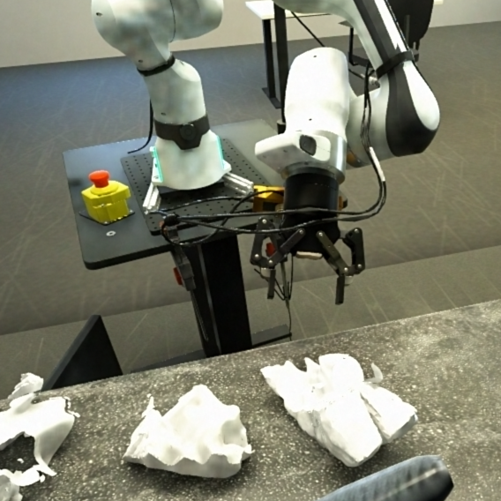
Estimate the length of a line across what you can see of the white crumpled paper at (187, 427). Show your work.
Actual span: about 11.8 cm
Edges: (143, 419), (246, 440)
Span in pixels = sqrt((246 - 143)^2 + (440 - 419)^2) = 105 px
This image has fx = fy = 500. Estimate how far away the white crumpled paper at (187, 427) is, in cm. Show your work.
Depth = focal length * actual span / span in pixels = 500 * 11.8 / 105 = 56.2 cm
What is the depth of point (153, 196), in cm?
114.8
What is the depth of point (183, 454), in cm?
53.3
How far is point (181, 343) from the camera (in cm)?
202.5
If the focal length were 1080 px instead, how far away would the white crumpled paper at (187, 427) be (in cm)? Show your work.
Depth = focal length * actual span / span in pixels = 1080 * 11.8 / 105 = 121.4 cm
